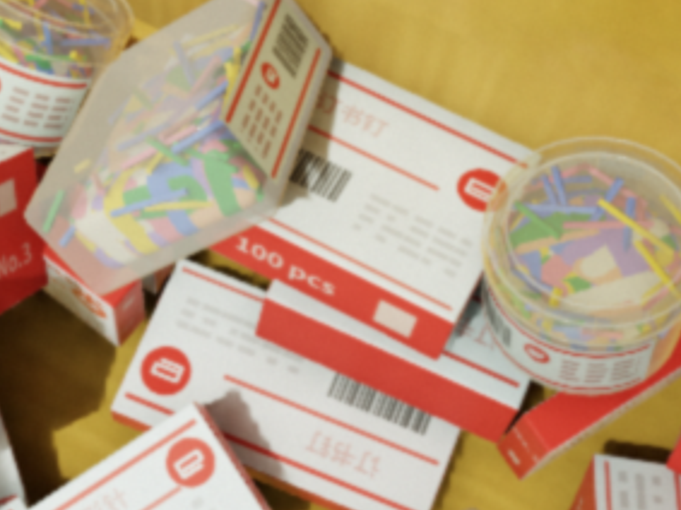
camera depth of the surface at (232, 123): 0.337 metres
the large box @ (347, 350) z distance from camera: 0.387 metres
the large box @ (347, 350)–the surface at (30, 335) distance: 0.092 metres
